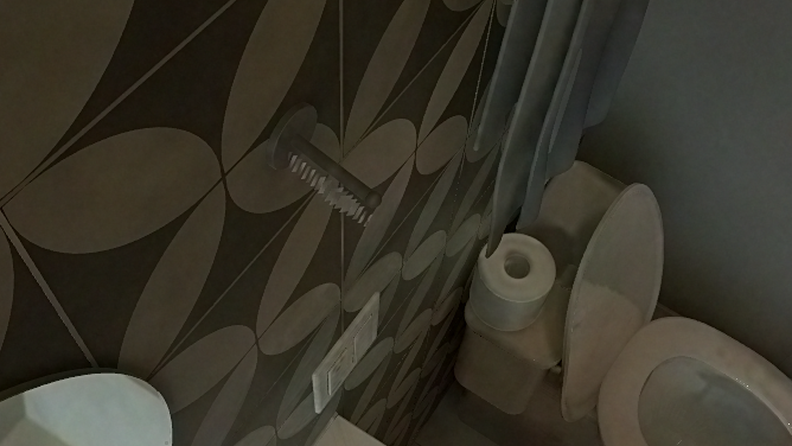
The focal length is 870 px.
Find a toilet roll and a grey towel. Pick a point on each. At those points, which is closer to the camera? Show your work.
Toilet roll: pixel (522, 274), depth ≈ 134.3 cm
Grey towel: pixel (582, 71), depth ≈ 86.2 cm
Comparison: 86.2 < 134.3
Closer: grey towel
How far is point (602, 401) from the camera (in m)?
1.587
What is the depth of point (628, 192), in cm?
134.3
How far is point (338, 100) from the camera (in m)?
0.566
